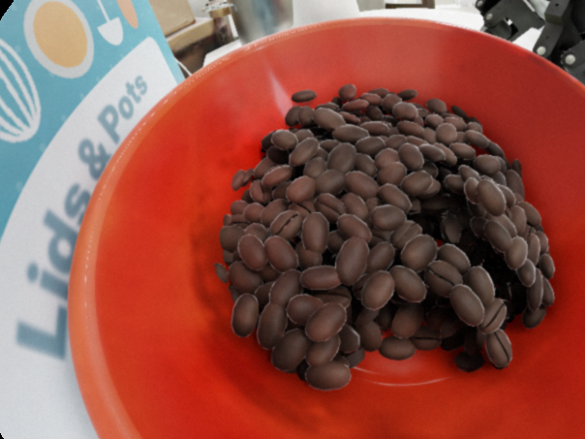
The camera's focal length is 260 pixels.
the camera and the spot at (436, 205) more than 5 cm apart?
yes
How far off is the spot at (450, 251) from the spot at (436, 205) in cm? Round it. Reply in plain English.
The straight-line distance between the spot at (436, 205) and the spot at (450, 251) is 2 cm.
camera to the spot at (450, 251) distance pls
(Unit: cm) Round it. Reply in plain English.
The depth of the spot at (450, 251) is 6 cm.
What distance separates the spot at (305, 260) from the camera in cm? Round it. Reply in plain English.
The camera sees the spot at (305, 260) at a depth of 7 cm.
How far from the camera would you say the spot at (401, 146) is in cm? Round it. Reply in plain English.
The range from the camera to the spot at (401, 146) is 8 cm.
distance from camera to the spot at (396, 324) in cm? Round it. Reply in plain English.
From the lens, the spot at (396, 324) is about 6 cm away.
